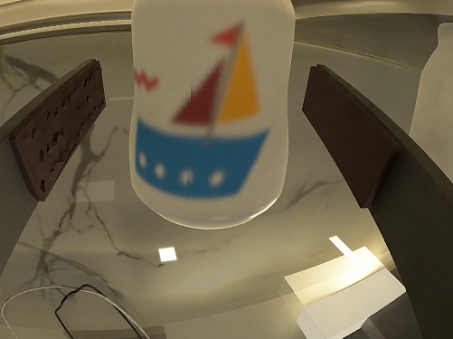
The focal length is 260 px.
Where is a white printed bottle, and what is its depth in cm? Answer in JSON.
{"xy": [221, 174], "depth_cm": 6.7}
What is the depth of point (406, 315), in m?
0.60
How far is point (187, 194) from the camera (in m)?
0.07
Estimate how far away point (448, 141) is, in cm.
7.8
